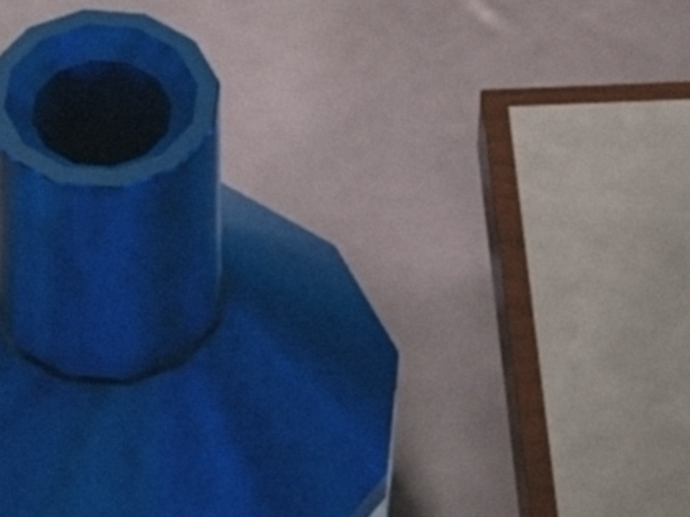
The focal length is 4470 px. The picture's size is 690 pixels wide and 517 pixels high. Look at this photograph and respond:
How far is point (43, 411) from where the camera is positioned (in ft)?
2.09

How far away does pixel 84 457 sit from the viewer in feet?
2.09

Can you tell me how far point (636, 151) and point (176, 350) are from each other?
0.09m

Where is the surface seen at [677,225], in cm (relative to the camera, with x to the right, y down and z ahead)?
(5.0, -0.5, 67.1)

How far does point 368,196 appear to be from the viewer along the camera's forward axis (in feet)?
2.38

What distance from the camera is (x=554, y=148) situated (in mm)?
680

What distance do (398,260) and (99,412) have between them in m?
0.10

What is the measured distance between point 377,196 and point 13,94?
12.4cm

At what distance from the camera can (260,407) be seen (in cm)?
64.5

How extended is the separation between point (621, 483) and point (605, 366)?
2.1 cm

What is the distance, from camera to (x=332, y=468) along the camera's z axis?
65.1 cm

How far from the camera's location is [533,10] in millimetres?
752

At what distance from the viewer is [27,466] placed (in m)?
0.64

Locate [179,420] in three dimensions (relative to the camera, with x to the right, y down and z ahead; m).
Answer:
(-0.024, 0.023, 0.638)
